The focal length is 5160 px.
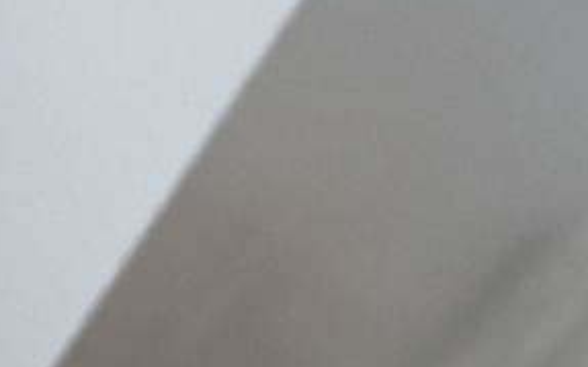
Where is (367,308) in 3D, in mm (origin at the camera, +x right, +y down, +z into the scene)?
(21, 35, 1447)

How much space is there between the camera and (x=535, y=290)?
144.9 cm

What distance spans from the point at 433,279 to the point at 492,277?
1.7 cm

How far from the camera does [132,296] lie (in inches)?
57.08

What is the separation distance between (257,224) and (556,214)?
0.278 ft

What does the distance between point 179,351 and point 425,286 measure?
0.236ft

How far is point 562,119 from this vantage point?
4.843ft

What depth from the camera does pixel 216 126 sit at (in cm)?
148.2

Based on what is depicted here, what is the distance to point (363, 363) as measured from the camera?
1438 mm

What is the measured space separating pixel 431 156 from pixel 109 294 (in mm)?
101

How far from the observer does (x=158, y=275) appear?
145.3cm

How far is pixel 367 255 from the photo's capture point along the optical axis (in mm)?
1455

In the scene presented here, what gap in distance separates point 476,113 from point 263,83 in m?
0.062

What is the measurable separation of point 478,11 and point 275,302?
0.112m

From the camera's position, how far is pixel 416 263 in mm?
1454

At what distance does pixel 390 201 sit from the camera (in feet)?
4.802

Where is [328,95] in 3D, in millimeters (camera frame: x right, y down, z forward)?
(10, -25, 1482)

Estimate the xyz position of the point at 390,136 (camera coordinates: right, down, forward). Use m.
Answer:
(0.028, -0.013, 1.475)
